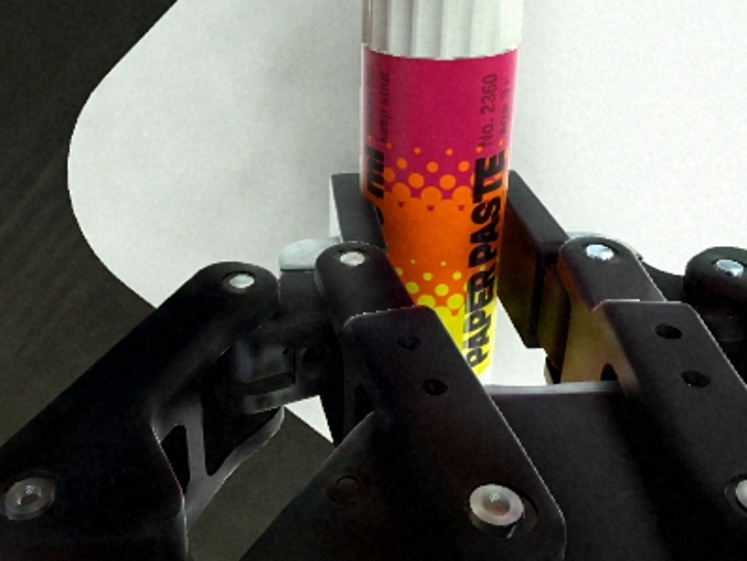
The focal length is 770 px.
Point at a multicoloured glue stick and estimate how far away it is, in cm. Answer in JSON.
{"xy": [431, 59], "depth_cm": 13.3}
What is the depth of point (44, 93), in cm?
83.3
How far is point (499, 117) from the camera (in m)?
0.140
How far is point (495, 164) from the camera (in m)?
0.144
